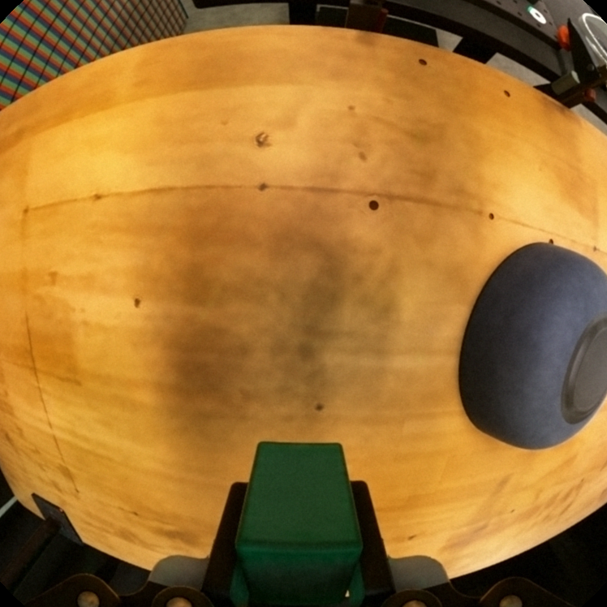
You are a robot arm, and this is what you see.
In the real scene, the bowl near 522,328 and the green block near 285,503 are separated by 156 millimeters, point to point.
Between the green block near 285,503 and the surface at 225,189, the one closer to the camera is the green block near 285,503.
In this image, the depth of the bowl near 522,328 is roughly 131 millimeters.
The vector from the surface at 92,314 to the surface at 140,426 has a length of 96 millimeters.
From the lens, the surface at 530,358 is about 124 millimeters away.
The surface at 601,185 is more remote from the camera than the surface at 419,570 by 118 millimeters.
